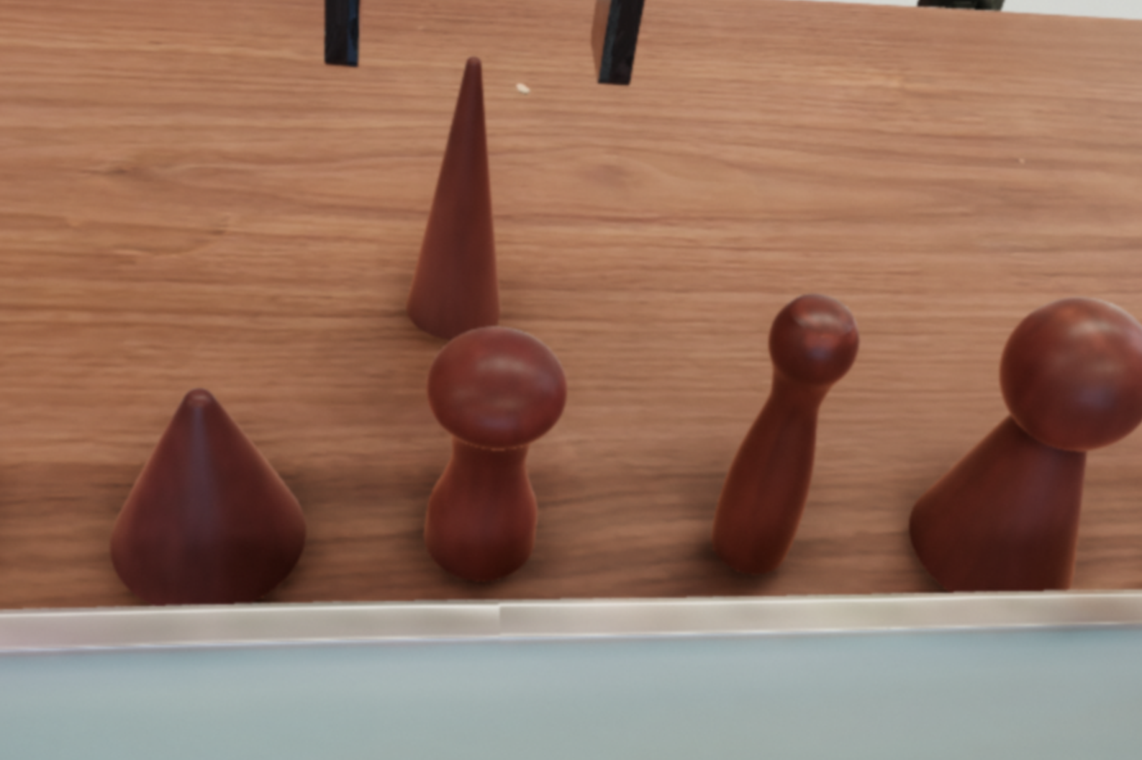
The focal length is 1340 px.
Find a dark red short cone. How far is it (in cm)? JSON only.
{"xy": [215, 541], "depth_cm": 26.8}
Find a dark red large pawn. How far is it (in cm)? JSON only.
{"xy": [1034, 480], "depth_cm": 28.6}
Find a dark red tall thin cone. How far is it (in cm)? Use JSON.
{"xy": [459, 203], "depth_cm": 32.3}
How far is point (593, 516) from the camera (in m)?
0.31
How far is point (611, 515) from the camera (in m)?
0.31
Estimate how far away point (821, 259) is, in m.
0.39
